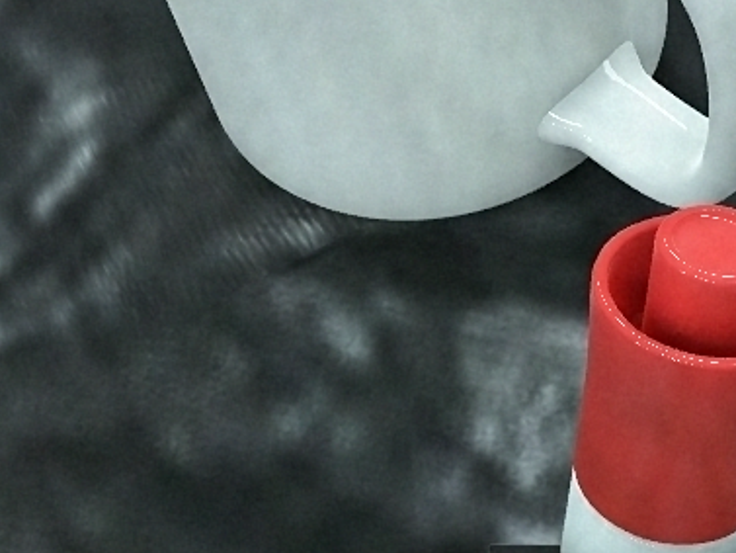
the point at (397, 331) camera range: 11.8 inches
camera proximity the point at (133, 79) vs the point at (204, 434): the point at (204, 434)
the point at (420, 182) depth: 11.8 inches
